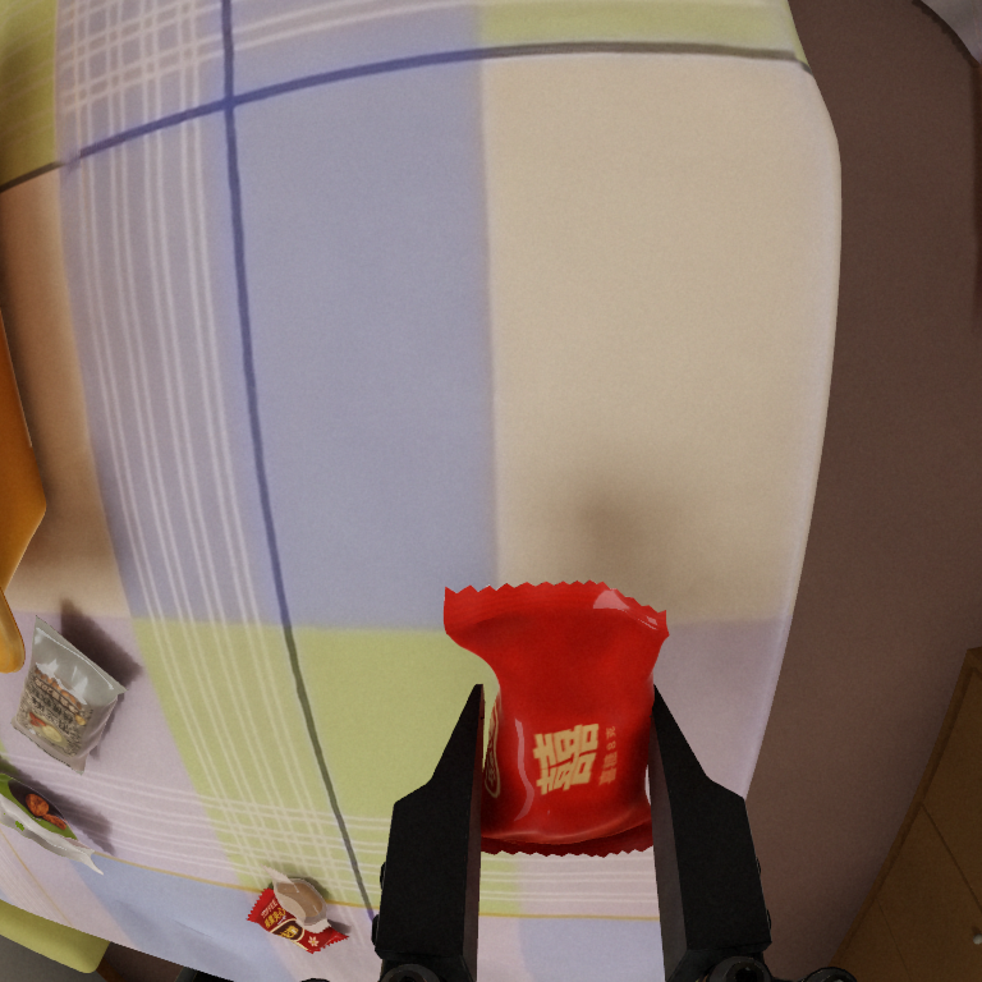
how far is the brown candy seen at (302, 893) away from the gripper tips
I need it in millimeters.
211 millimeters

how far is the red wrapped candy seen at (279, 923) away from the gripper tips
I need it in millimeters.
245 millimeters

how far is the white snack pack seen at (53, 830) away from the gripper tips
I need it in millimeters.
304 millimeters

how far is the grey snack packet seen at (53, 710) away from the gripper tips
I need it in millimeters.
219 millimeters

